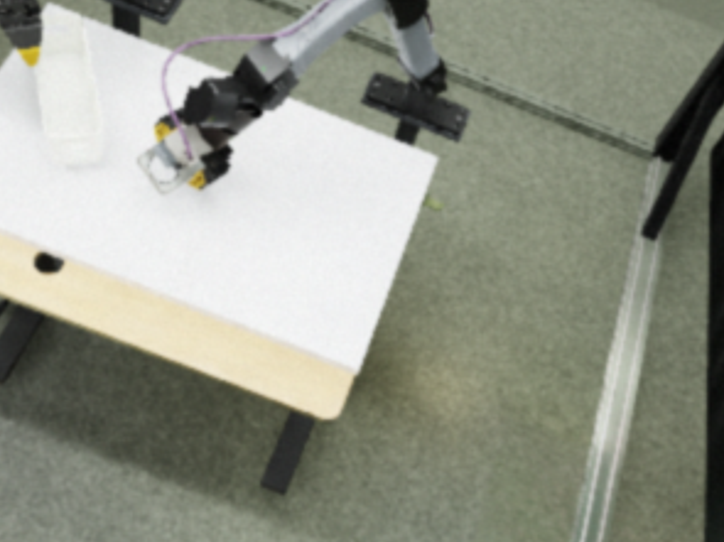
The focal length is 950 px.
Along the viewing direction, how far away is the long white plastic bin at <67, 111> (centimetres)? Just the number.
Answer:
175
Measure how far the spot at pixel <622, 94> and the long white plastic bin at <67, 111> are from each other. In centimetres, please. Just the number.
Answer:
184
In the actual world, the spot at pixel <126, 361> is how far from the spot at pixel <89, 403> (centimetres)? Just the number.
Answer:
13
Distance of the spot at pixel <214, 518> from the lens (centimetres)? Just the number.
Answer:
203
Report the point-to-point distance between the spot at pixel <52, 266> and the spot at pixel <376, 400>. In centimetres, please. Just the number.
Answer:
80
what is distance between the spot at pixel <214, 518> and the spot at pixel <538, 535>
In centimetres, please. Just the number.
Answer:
74
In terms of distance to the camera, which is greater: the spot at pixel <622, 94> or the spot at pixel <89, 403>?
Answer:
spot at pixel <622, 94>
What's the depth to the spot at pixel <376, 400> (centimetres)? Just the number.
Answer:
225
